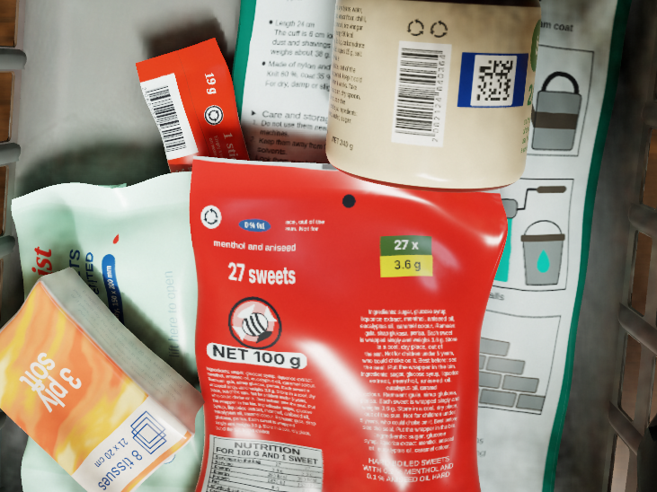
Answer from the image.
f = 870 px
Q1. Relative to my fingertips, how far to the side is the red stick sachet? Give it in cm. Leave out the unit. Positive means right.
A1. -2.8

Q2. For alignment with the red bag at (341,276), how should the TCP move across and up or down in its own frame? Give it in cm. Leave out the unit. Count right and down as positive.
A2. (2.5, 10.5)

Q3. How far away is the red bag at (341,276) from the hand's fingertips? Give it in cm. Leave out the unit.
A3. 19.4

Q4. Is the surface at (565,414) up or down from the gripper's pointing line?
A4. down

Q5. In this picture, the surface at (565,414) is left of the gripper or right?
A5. right

